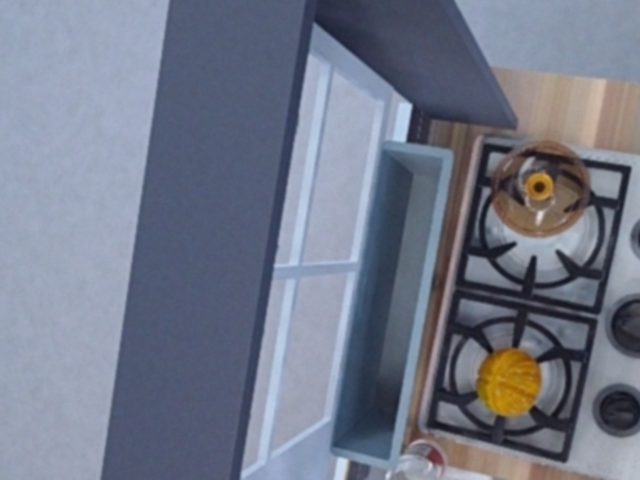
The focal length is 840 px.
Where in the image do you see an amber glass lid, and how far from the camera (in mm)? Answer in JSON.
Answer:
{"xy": [553, 185], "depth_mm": 744}

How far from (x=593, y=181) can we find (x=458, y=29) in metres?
0.378

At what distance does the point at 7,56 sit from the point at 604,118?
1.199m

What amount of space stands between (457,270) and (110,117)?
921mm

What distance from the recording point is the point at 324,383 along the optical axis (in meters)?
1.408

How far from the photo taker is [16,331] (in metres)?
1.593

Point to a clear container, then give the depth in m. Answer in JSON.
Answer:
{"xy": [432, 459], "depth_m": 0.767}

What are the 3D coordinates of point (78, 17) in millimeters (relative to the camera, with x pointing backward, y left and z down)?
(-1554, 435, -400)

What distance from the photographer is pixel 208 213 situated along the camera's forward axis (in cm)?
32.1

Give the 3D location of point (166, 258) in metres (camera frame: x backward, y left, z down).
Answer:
(-0.326, 0.059, 0.007)

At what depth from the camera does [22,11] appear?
5.216 feet

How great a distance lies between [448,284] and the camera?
0.813 metres

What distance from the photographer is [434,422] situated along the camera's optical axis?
79.9 centimetres

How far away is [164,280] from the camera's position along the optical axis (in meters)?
0.326

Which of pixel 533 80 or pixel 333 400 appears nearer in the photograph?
pixel 333 400

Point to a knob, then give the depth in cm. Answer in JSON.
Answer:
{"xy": [629, 329], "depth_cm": 73.5}

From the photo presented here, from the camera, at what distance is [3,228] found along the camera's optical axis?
1.602 metres

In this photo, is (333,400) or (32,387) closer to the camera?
(333,400)

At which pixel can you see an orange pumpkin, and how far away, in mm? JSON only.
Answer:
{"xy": [509, 388], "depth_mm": 732}

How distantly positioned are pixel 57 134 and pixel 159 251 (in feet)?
4.340

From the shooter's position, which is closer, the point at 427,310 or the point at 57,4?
the point at 427,310
